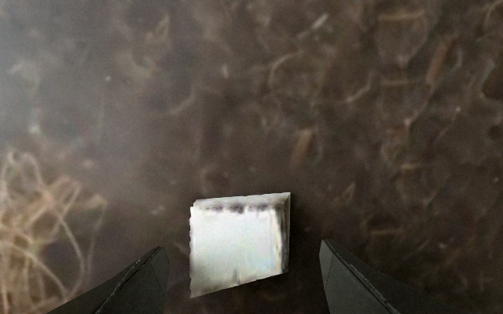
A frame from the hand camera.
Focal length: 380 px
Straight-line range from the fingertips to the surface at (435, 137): 9 cm.
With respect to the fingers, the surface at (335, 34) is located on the right.
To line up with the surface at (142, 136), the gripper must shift left.
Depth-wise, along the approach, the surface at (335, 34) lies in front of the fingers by 6 cm.
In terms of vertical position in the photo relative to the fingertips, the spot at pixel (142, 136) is further up.
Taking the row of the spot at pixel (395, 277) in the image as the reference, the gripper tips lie above it.
